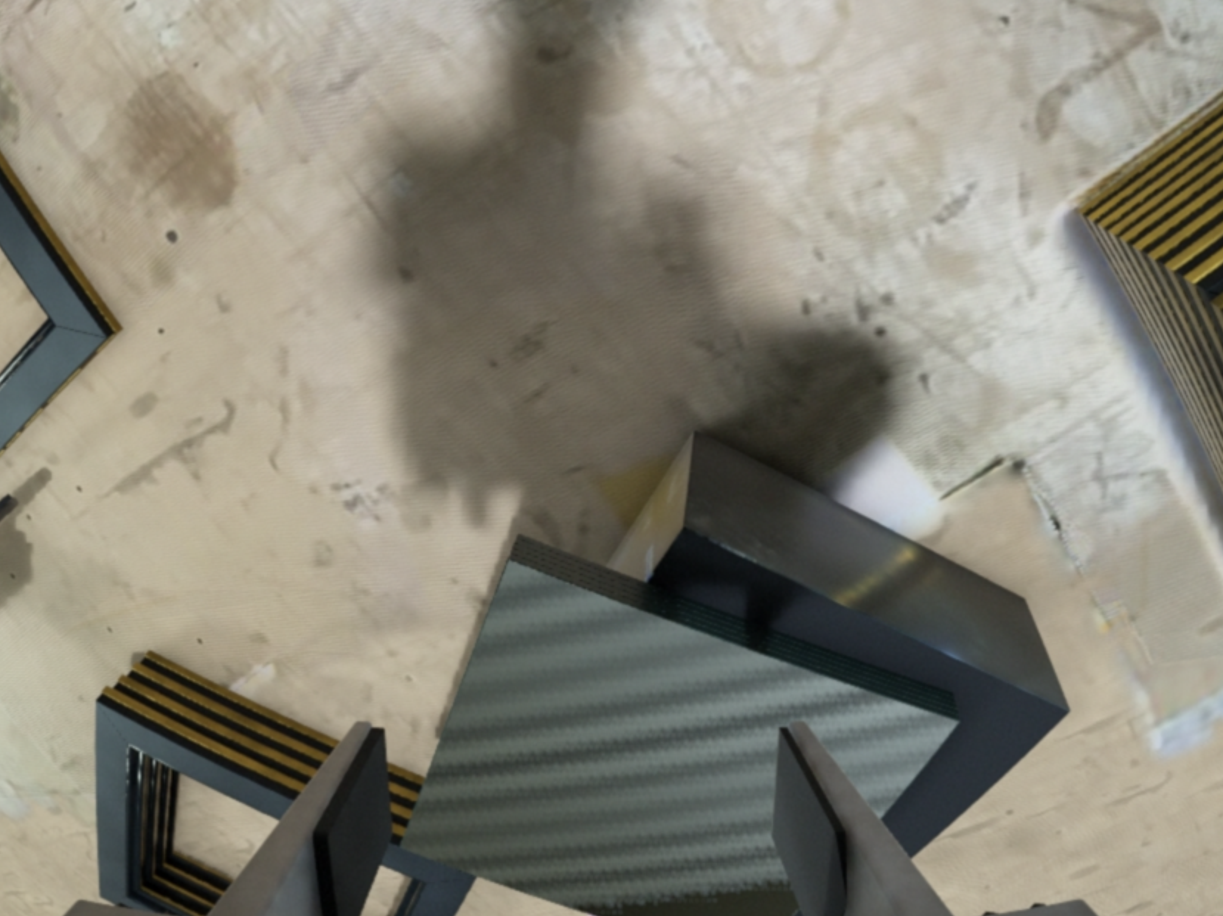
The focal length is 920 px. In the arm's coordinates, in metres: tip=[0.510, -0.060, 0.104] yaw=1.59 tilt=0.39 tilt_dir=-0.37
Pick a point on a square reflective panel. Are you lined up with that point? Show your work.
Square reflective panel: at (552, 797)
Going straight down, the gripper lands at: (650, 451)
Error right in the picture ≈ -0.024 m
Error up in the picture ≈ -0.101 m
Picture right, in the arm's axes = (cos(yaw), sin(yaw)) = (cos(1.59), sin(1.59)) = (-0.019, 1.000)
Picture up, in the arm's axes = (-sin(yaw), cos(yaw)) = (-1.000, -0.019)
Move = error right · picture right + error up · picture up = -0.024 · (-0.019, 1.000) + (-0.101) · (-1.000, -0.019) = (0.101, -0.022) m
Target = tip + move = (0.510, -0.060) + (0.101, -0.022) = (0.611, -0.082) m
Distance to move = √(0.101² + (-0.022)²) = 0.103 m
Lined up (within 0.02 m)? 0.103 ≥ 0.02, so no
